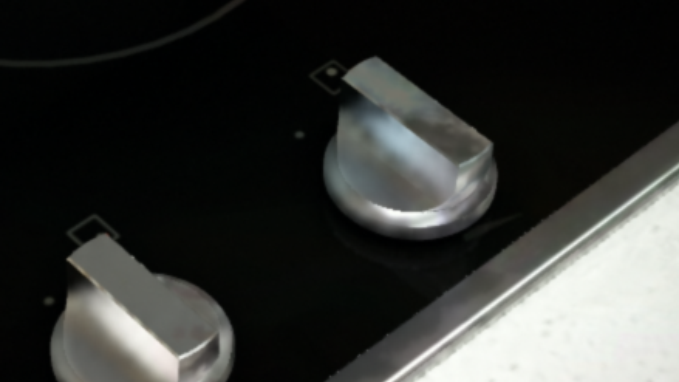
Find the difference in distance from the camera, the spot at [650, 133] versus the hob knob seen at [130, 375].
About 6.9 cm.
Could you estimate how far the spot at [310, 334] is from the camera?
About 47.9 cm.
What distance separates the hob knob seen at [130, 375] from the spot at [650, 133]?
Looks like 15.0 cm.
